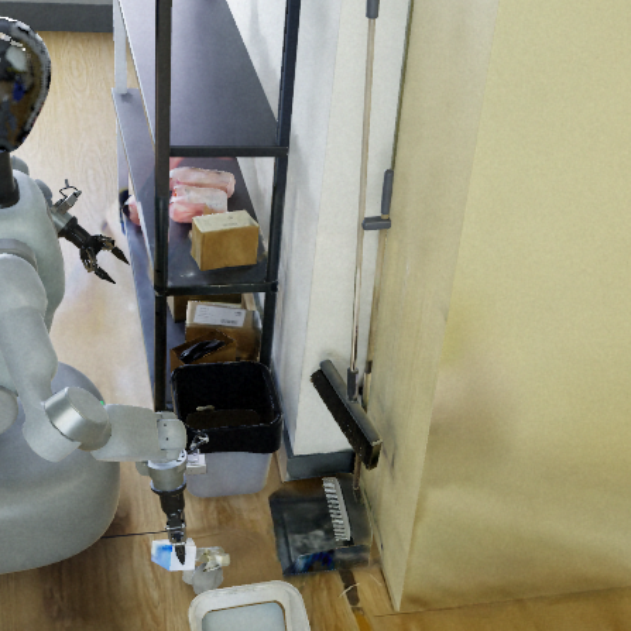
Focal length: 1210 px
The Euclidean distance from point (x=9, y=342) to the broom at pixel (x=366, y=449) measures 0.83 m.
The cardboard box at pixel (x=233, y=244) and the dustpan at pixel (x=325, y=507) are 0.67 m apart.
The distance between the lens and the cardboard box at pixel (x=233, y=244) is 2.88 m.
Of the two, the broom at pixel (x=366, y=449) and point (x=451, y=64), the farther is the broom at pixel (x=366, y=449).
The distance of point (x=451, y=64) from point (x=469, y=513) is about 0.95 m.
